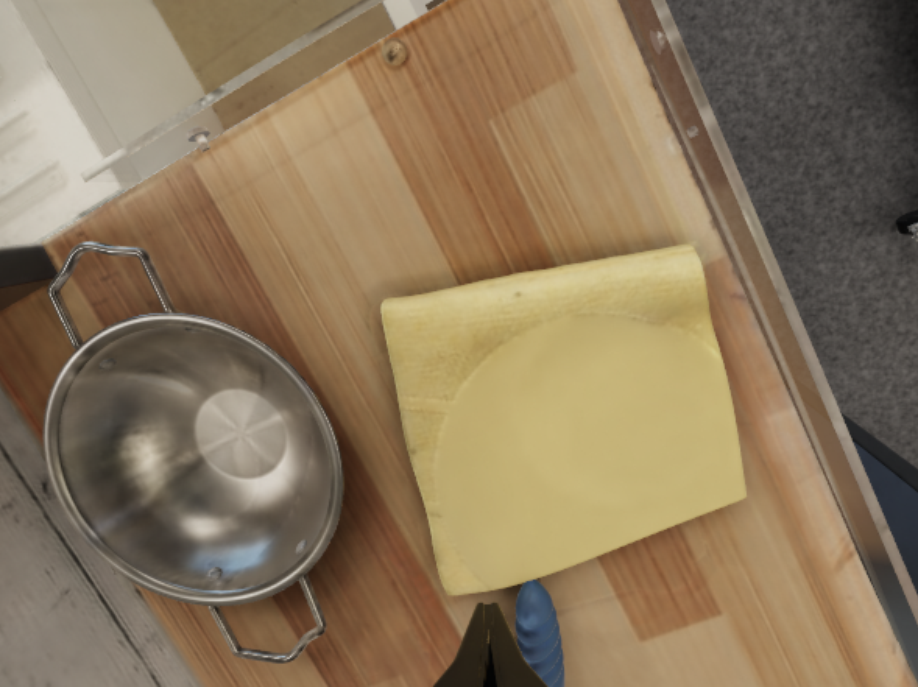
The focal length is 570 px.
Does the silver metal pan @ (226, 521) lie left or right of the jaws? left
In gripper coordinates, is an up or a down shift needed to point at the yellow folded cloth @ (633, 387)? up
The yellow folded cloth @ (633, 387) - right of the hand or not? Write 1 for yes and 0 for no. 1
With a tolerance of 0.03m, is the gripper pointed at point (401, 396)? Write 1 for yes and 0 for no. 0
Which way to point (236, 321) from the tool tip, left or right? left
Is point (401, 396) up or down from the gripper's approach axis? up
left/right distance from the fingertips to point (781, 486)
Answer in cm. 9.7 right
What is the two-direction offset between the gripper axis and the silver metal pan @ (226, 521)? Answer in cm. 9.3 left; 1.1 up
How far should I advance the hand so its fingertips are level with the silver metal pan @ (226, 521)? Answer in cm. 5.3
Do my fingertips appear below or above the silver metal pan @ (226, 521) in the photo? below
